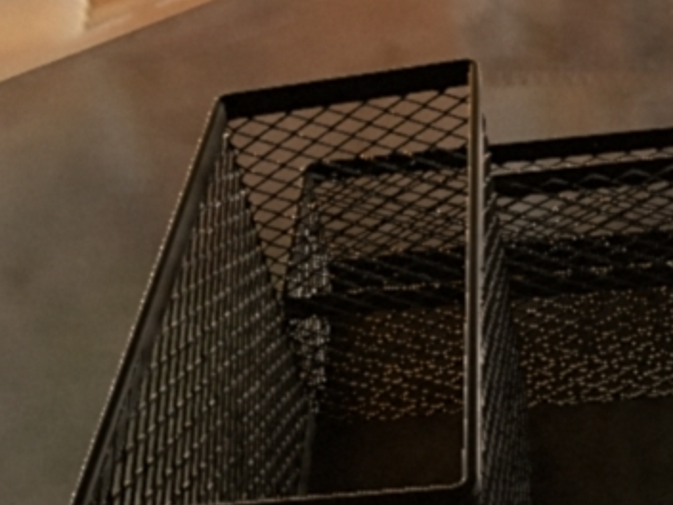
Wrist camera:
Distance, the spot at <21, 14> to the black mesh desk organizer at <498, 437>?
Around 33.2 centimetres.
between the black mesh desk organizer at <498, 437> and the spot at <75, 469> which is further from camera
The spot at <75, 469>.
For this image, determine the depth of the spot at <578, 272>.
Around 25.6 centimetres.
